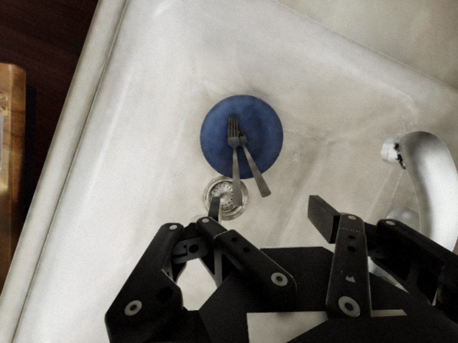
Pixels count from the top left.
Q: How far forward is the spot at (x=457, y=91), measured from the fingertips along where the gripper points?
A) 0.371 meters
B) 0.124 meters
C) 0.643 meters
D) 0.214 meters
A: B
Q: Teleop check — nudging the hand 0.65 meters forward, would it still be short of the large fork located at (x=232, y=140)?
A) Yes
B) No
A: B
Q: how far to the spot at (x=101, y=248) from gripper tips in each direction
A) 0.250 meters right, 0.141 meters down and 0.122 meters forward
B) 0.250 meters left, 0.141 meters down and 0.122 meters forward
C) 0.250 meters left, 0.141 meters up and 0.122 meters forward
D) 0.250 meters right, 0.141 meters up and 0.122 meters forward
A: B
Q: In the image from the wrist camera, what shift lines the gripper up on the large fork located at (x=232, y=140)?
A) 0.019 meters left and 0.029 meters up
B) 0.019 meters left and 0.029 meters down
A: A
Q: Where is the spot at (x=457, y=91) left-right relative to the gripper fingers, and how far?
A) 0.292 meters right
B) 0.292 meters left
A: A
Q: Forward gap along the tool axis between gripper tips and the small fork located at (x=254, y=170)?
A) 0.109 meters
B) 0.053 meters
C) 0.224 meters
D) 0.461 meters
A: C
Q: Where is the spot at (x=296, y=13) left-right relative to the gripper fingers, and how far?
A) 0.057 meters left
B) 0.057 meters right
A: B
Q: how far forward along the gripper's pointing direction is the blue bowl located at (x=247, y=108) relative to the finger tips
A) 0.528 meters
B) 0.278 meters
A: B
